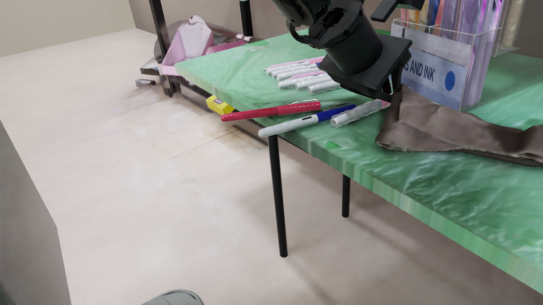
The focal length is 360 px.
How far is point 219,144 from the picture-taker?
147.1 cm

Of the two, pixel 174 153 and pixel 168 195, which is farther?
pixel 174 153

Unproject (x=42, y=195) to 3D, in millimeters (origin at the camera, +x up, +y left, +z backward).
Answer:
(-151, 802, -1270)

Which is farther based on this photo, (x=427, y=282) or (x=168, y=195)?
(x=168, y=195)

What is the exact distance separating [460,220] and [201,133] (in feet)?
4.463

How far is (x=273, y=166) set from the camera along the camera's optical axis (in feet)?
2.581

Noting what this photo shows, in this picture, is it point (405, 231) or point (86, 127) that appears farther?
point (86, 127)

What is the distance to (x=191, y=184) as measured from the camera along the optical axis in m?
1.250

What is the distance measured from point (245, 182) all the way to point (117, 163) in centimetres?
54.5

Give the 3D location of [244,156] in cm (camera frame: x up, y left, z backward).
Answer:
(-1.5, 10.4, -137.7)

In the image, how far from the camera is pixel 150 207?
1161mm

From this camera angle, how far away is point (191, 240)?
1.017 meters

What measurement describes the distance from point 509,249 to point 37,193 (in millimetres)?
341

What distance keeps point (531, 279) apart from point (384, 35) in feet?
0.941

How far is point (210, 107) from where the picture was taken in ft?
4.839

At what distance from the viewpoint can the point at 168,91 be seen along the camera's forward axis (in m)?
2.047

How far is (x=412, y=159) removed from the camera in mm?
382
